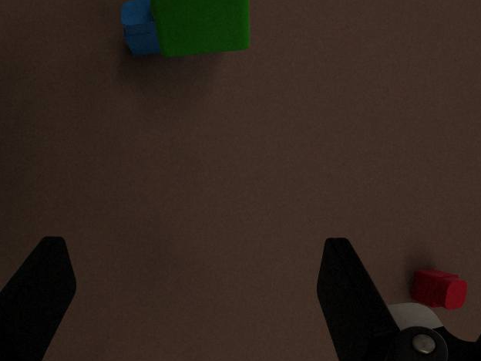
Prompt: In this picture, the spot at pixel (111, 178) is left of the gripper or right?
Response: Left

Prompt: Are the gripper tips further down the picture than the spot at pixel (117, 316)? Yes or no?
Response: No

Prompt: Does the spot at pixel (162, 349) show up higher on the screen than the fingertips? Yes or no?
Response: No

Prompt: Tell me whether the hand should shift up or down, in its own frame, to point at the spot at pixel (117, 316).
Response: Down

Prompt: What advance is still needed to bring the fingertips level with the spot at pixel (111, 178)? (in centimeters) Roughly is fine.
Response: About 18 cm

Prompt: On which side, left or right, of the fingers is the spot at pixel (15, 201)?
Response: Left

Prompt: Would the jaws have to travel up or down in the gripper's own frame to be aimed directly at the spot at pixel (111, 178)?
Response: Down

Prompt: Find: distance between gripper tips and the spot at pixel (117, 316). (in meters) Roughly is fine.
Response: About 0.22 m

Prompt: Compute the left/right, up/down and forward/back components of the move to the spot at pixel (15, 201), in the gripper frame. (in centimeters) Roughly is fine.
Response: 20 cm to the left, 7 cm down, 17 cm forward

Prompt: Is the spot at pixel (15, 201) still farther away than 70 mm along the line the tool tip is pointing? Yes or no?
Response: Yes

